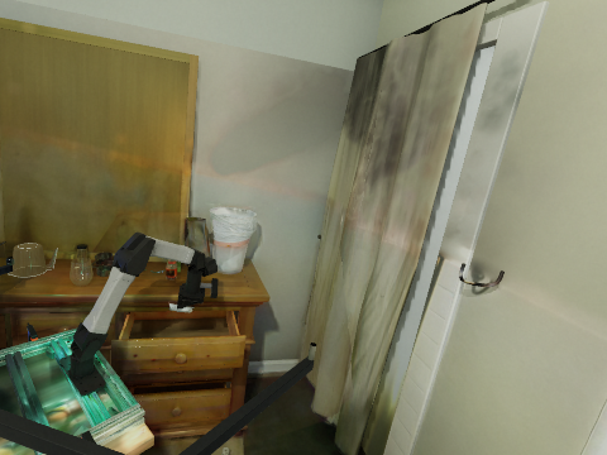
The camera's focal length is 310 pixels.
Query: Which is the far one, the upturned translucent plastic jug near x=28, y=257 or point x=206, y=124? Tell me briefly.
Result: I think point x=206, y=124.
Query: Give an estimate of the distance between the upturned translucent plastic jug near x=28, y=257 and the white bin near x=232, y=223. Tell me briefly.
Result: Approximately 90 cm.
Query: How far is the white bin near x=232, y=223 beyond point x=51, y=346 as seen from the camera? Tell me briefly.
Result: Approximately 54 cm.
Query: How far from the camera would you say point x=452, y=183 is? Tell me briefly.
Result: It's 134 cm away.
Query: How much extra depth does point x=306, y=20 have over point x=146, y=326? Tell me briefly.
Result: About 22 cm.
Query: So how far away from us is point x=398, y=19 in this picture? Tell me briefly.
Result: That's 168 cm.
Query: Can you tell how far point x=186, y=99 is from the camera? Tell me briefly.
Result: About 153 cm from the camera.
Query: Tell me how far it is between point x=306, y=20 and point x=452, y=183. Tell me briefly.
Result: roughly 116 cm
